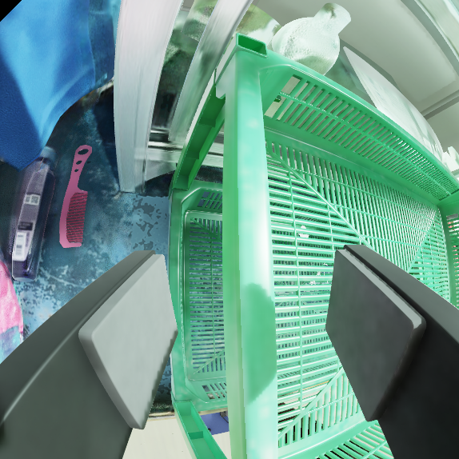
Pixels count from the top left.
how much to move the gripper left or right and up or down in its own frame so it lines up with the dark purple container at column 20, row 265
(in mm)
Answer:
left 278 millimetres, down 42 millimetres
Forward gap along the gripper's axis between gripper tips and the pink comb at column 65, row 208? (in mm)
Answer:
208 millimetres
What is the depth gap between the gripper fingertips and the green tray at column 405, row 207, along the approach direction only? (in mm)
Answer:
185 millimetres
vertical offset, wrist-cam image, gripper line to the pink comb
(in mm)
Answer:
up 10 millimetres
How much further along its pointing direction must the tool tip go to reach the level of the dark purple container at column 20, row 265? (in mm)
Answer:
123 millimetres
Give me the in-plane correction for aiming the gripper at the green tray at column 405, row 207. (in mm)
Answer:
right 192 millimetres, up 8 millimetres
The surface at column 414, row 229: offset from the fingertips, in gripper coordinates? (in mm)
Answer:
right 207 millimetres, down 18 millimetres, forward 178 millimetres
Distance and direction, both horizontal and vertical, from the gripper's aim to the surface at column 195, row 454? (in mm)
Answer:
left 40 millimetres, down 149 millimetres
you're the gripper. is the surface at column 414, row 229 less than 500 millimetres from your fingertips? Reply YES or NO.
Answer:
YES
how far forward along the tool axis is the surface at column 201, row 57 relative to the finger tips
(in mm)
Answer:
100 millimetres
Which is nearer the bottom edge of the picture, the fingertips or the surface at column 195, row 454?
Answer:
the surface at column 195, row 454
